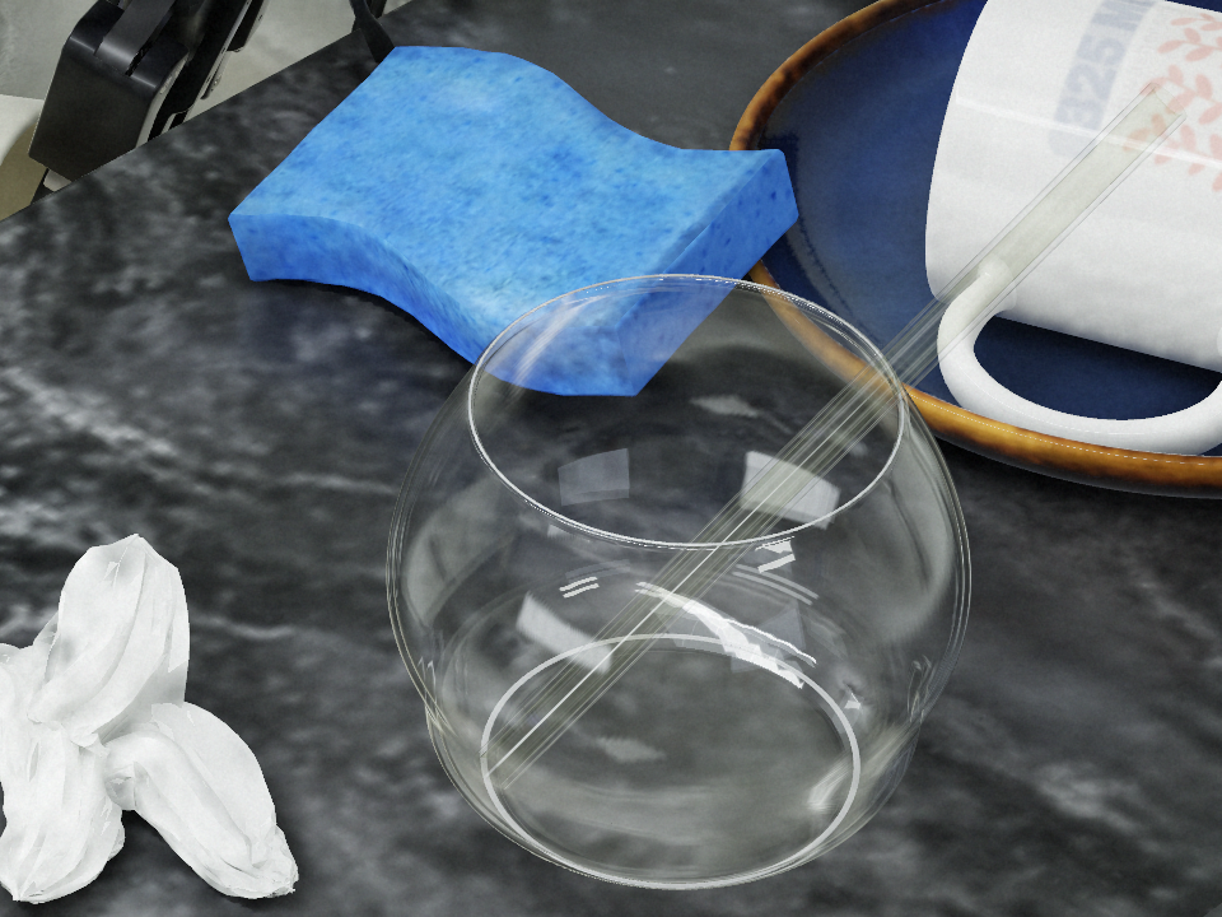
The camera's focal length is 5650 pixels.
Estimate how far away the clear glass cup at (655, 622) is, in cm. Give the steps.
Real span ~ 13.2 cm
Endpoints: (545, 859), (806, 299)
Span in pixels = sqrt((806 - 545)**2 + (859 - 299)**2) = 618 px
Depth = focal length * real span / span in pixels = 5650 * 13.2 / 618 = 120.7 cm
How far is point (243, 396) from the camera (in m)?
1.33
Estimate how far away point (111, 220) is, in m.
1.38
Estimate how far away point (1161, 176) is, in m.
1.27
